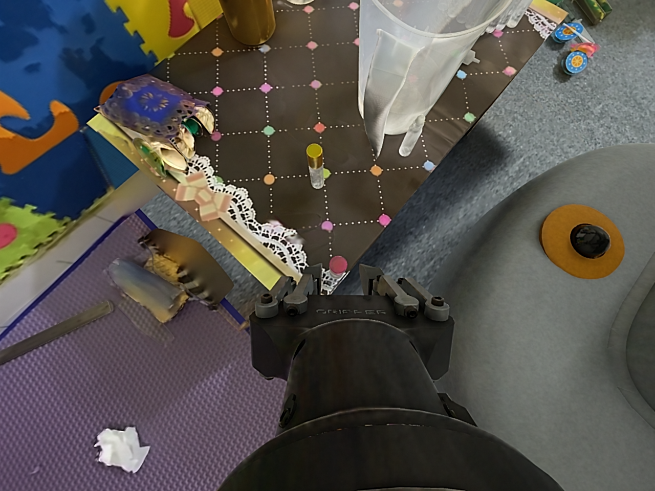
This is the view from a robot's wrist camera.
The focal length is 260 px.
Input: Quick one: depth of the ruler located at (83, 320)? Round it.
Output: 55 cm
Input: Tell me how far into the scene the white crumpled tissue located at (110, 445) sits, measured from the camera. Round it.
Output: 48 cm
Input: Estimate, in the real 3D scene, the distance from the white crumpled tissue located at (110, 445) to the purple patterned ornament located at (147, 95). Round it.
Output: 60 cm
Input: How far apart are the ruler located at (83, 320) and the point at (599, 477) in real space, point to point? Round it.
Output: 84 cm
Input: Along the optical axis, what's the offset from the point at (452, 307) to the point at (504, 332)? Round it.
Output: -6 cm
